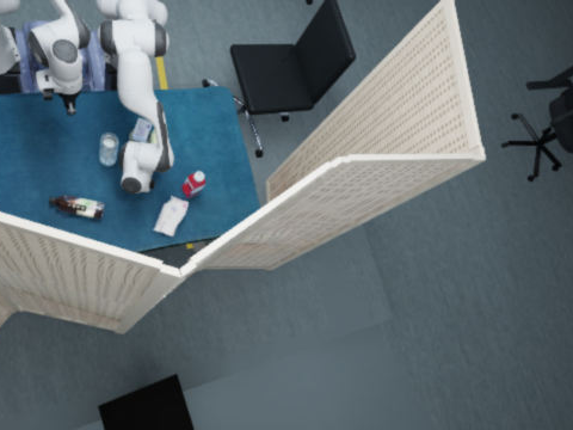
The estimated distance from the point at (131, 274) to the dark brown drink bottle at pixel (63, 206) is 0.8 m.
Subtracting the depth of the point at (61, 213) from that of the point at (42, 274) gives -0.5 m.
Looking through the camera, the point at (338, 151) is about 2.1 m away.
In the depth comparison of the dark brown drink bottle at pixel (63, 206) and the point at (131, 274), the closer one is the point at (131, 274).
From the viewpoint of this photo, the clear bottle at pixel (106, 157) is 1.8 m away.
